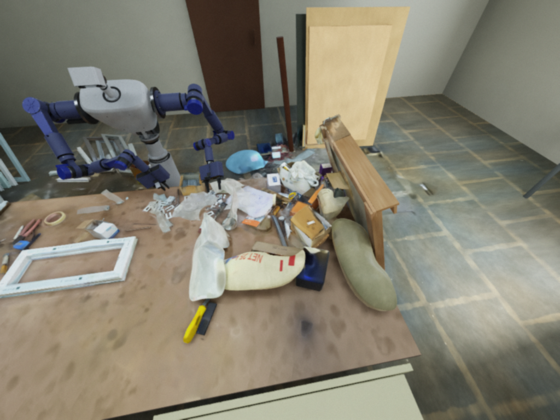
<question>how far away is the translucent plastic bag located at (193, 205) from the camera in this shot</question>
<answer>Around 1413 mm.</answer>
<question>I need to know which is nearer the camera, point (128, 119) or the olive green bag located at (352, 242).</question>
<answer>The olive green bag located at (352, 242) is nearer the lens.</answer>
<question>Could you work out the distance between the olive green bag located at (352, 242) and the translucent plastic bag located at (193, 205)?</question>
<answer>Looks like 975 mm.</answer>
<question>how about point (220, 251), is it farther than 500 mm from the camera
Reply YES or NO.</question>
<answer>YES</answer>
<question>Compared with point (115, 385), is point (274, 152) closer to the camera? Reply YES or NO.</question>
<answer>NO</answer>
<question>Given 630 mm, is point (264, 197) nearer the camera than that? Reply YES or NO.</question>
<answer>NO</answer>
